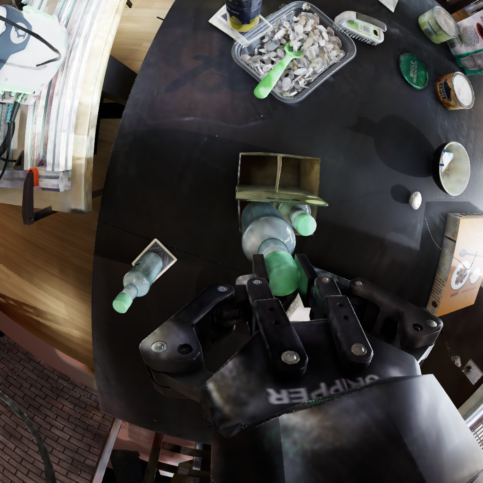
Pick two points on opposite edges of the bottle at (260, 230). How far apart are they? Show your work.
Real span ~ 4.4 cm
Endpoints: (242, 233), (290, 226)
Span in pixels = sqrt((290 - 242)**2 + (233 - 226)**2) = 49 px
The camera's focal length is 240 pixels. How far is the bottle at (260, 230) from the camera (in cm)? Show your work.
Depth = focal length * real span / span in pixels = 240 * 4.4 / 49 = 21.6 cm
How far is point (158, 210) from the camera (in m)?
0.435
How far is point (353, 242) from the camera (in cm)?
45.9
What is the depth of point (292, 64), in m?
0.312
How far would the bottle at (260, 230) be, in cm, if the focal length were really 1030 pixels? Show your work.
Depth = focal length * real span / span in pixels = 1030 * 4.4 / 49 = 92.5 cm
